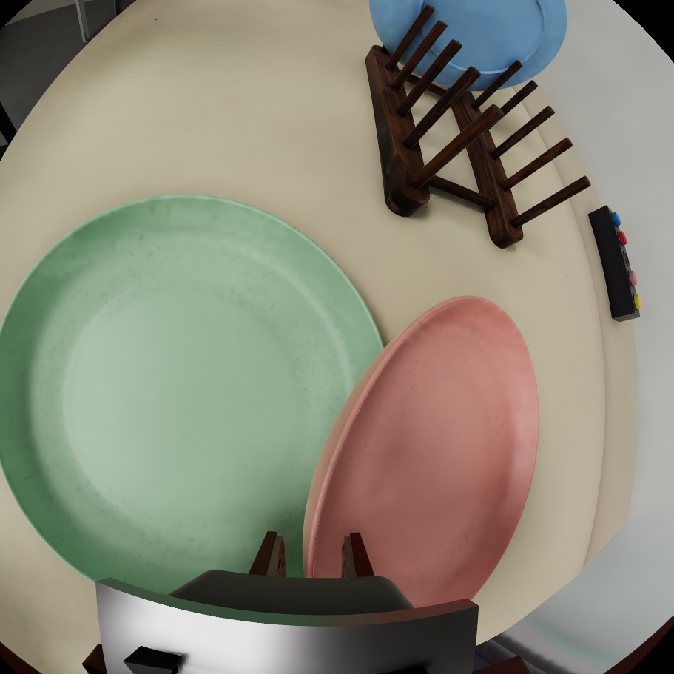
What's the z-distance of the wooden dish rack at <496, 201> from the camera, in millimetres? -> It's 217 millimetres away.
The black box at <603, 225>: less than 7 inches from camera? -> No
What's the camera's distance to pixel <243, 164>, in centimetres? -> That's 16.4 centimetres.
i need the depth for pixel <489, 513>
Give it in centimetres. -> Estimated at 18.1 centimetres.
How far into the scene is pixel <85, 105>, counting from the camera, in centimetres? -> Around 12.9 centimetres.
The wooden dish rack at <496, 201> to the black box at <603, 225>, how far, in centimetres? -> Best guess: 29.8 centimetres.
